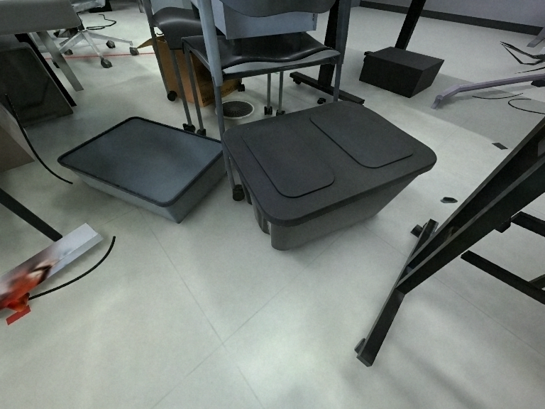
1. Estimate depth: the flat box @ (176, 172). Answer in a sentence.
Along the camera's viewing axis, the flat box @ (176, 172) is 789 mm out.
2. What's the range from the camera to the lidded storage box @ (292, 177)? Answer in a sentence.
From where the picture was taken, the lidded storage box @ (292, 177) is about 558 mm away.
3. In this photo, does the chair @ (274, 57) lie less than 1800 mm from the point the shot was taken from?
yes
4. From the camera's viewpoint, is pixel (400, 72) closer in than pixel (262, 183)?
no
5. From the lidded storage box @ (292, 177), how far is the chair @ (274, 57)? Answer in a sentence.
A straight line from the lidded storage box @ (292, 177) to the chair @ (274, 57) would be 481 mm long.
6. Between pixel (228, 36) and pixel (285, 181), which is at greater depth? Answer in a sentence.
Seen from the camera, of pixel (228, 36) and pixel (285, 181) the further one is pixel (228, 36).
7. I need to know: is pixel (377, 348) over 200 mm from the camera?
yes
